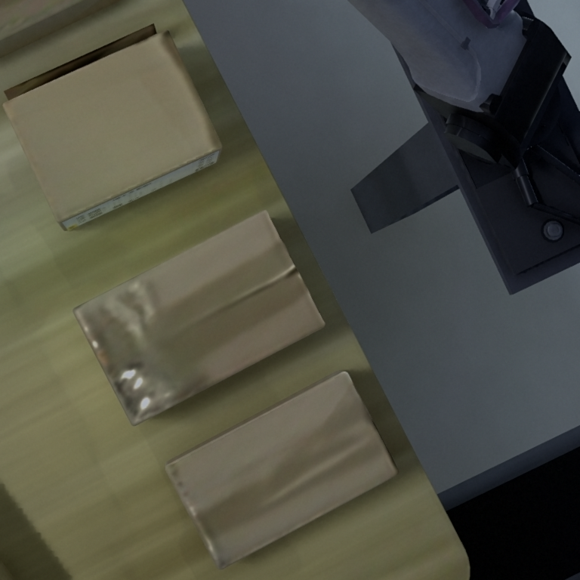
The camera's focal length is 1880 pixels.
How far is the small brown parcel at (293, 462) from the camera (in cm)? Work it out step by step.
Physical size ≈ 13.5 cm
Endpoints: (190, 517), (372, 420)
Apparent size = sqrt((372 - 190)^2 + (517 - 420)^2) = 206 px
Distance from the camera = focal length * physical size / apparent size = 1880 * 13.5 / 206 = 123.2 cm
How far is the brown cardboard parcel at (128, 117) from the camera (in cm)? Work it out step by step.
Physical size ≈ 11.7 cm
Endpoints: (29, 163), (195, 87)
Apparent size = sqrt((195 - 29)^2 + (163 - 87)^2) = 183 px
Distance from the camera = focal length * physical size / apparent size = 1880 * 11.7 / 183 = 120.2 cm
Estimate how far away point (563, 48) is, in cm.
116.6
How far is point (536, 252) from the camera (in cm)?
128.1
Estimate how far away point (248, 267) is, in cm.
119.7
